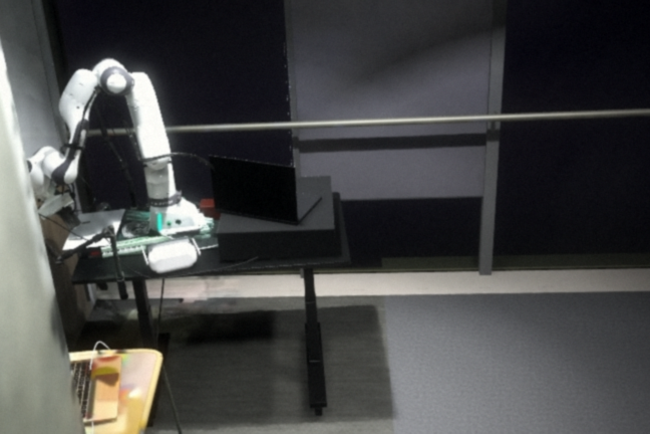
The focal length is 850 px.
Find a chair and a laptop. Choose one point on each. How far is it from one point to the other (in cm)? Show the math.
Chair: pixel (132, 413), depth ≈ 252.2 cm
Laptop: pixel (279, 194), depth ≈ 316.6 cm
Gap across the image ≈ 79.5 cm
Depth gap = 316.6 - 252.2 = 64.4 cm
Distance = √(gap across the image² + depth gap²) = √(79.5² + 64.4²) = 102.3 cm
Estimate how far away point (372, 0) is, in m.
3.851
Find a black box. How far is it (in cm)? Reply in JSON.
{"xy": [236, 240], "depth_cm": 319.5}
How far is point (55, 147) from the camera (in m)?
3.927
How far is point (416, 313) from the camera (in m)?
4.173
